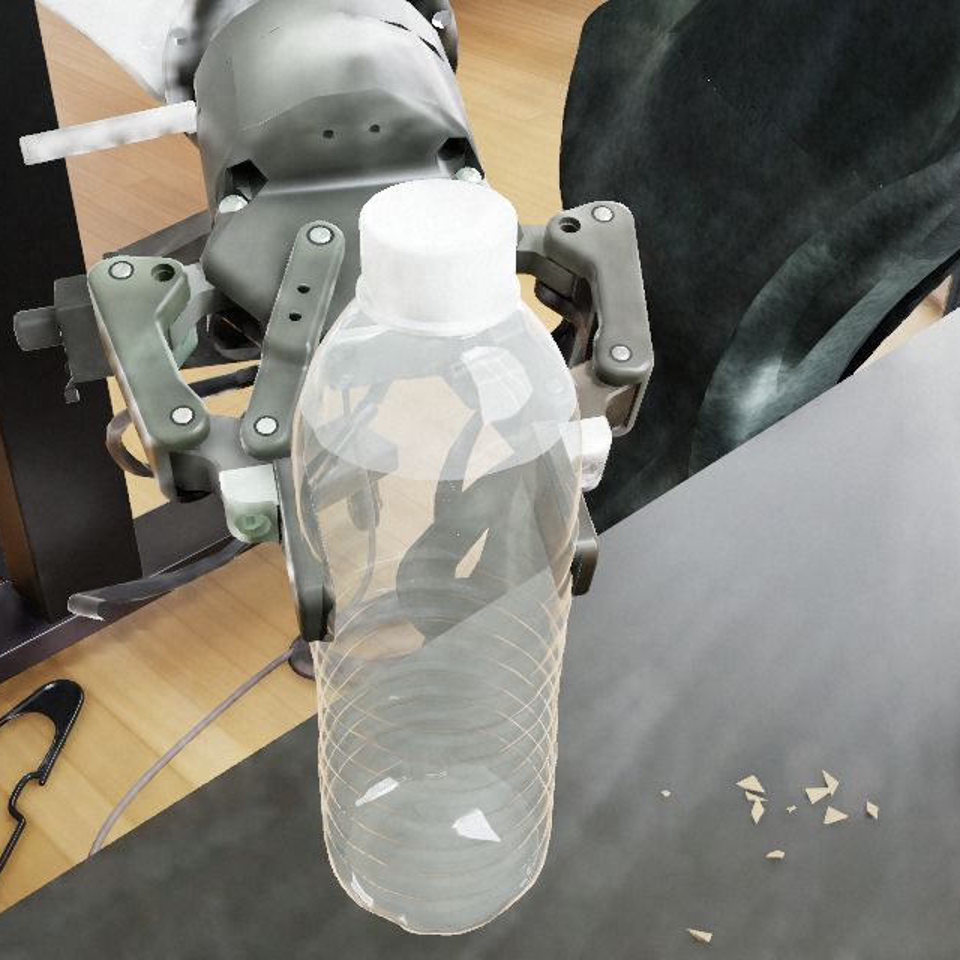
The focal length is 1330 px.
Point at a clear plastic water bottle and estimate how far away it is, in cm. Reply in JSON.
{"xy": [446, 645], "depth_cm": 27.9}
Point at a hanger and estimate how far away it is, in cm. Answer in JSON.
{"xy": [66, 704], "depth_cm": 109.5}
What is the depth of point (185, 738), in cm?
106.1
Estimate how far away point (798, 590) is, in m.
0.535
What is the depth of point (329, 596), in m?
0.283
